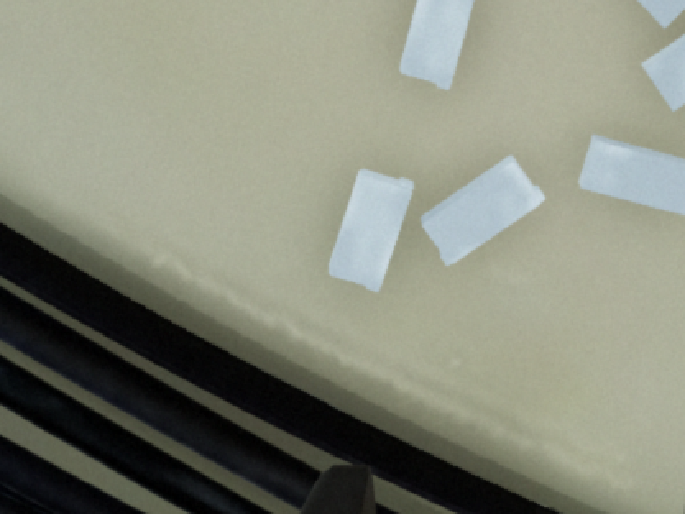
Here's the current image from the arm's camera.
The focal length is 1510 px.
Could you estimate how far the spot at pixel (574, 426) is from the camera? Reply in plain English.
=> In camera coordinates, the spot at pixel (574, 426) has a depth of 0.194 m.
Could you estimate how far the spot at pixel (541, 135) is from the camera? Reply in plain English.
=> The depth at the spot at pixel (541, 135) is 0.182 m.
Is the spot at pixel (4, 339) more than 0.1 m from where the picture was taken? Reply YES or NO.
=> YES.
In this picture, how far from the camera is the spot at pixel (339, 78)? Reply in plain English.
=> Relative to the camera, the spot at pixel (339, 78) sits at a depth of 0.180 m.
